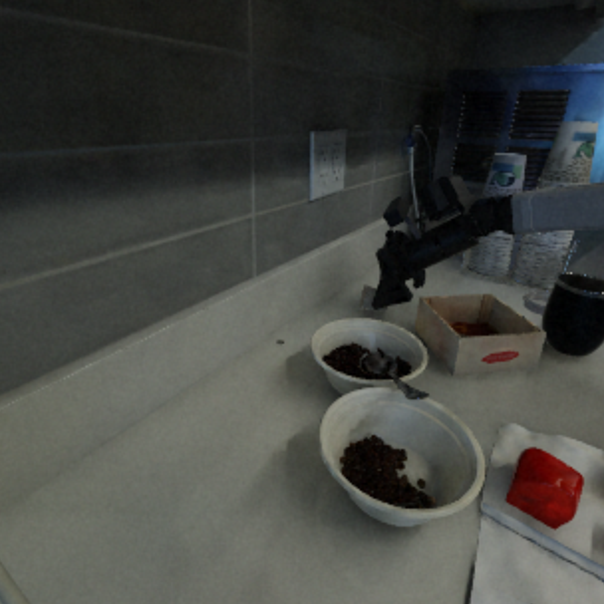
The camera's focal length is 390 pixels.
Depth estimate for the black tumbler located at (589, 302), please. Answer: 0.57m.
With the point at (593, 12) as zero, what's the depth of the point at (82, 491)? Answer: -0.63m.
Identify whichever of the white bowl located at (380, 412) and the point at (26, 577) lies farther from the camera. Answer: The white bowl located at (380, 412).
